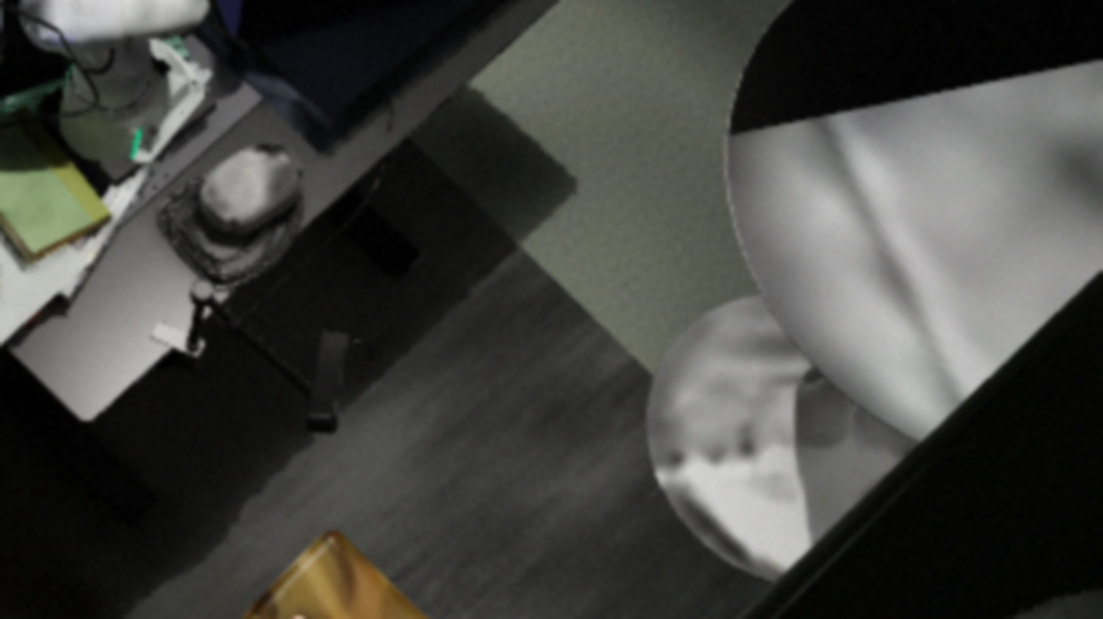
Query: Need depth of the green book near (40, 205) from the camera.
Result: 10.7 feet
Query: how long the white rounded block near (268, 190) in real life
Result: 0.5 feet
Query: Compute the depth of the cable coil near (293, 211) in camera coordinates.
Result: 11.2 feet
Query: Looking at the picture, what's the actual width of the white rounded block near (268, 190)?
Result: 0.4 feet
Query: Depth estimate for the white rounded block near (268, 190), please.
Result: 10.9 feet
